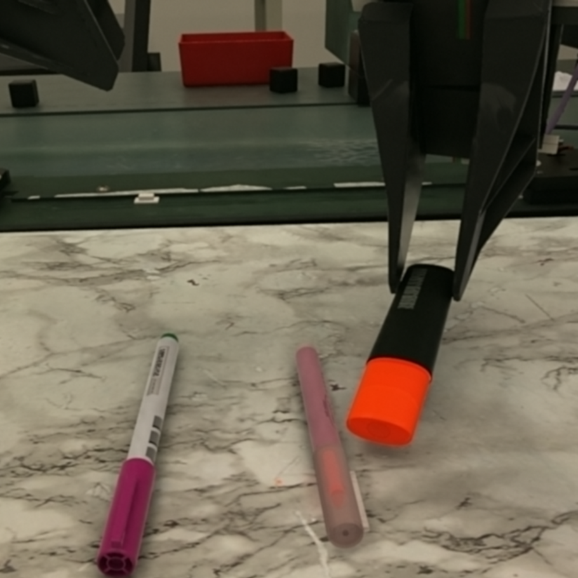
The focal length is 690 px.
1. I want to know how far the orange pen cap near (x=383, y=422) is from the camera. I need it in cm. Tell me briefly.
Roughly 25.7 centimetres from the viewpoint.
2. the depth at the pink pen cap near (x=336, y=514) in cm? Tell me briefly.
About 22.5 centimetres.
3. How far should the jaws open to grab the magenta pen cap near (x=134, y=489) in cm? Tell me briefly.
I'd say 1.3 centimetres.
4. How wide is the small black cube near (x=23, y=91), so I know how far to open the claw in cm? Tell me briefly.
It's about 3.6 centimetres across.
